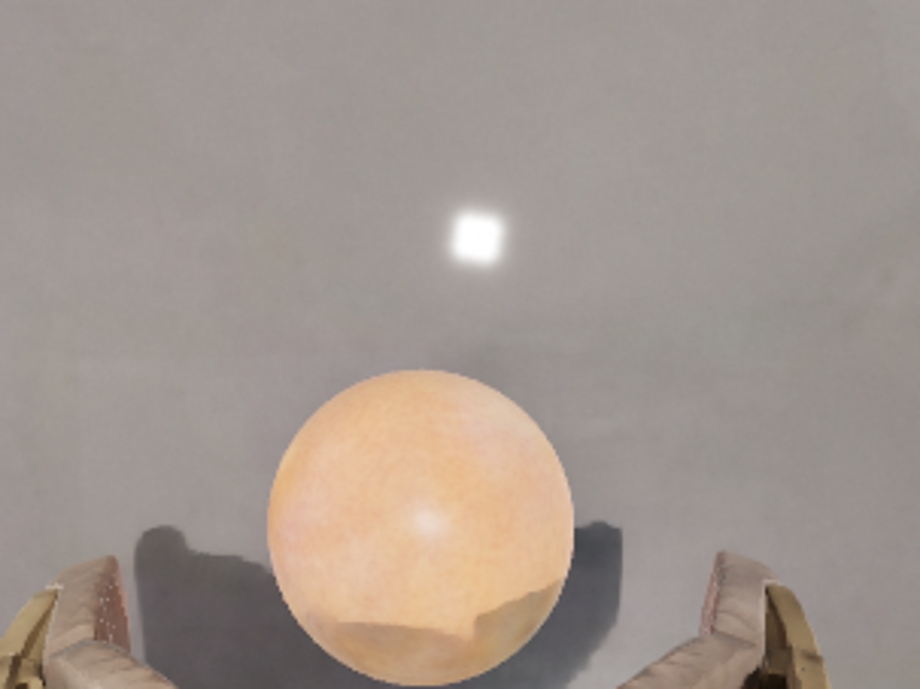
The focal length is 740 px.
> narrower than 10 centimetres, the orange? Answer yes or no.
yes
> Looking at this photo, what's the depth of the orange? No need to be exact. Reply in plain English.
The camera is 18 centimetres from the orange.
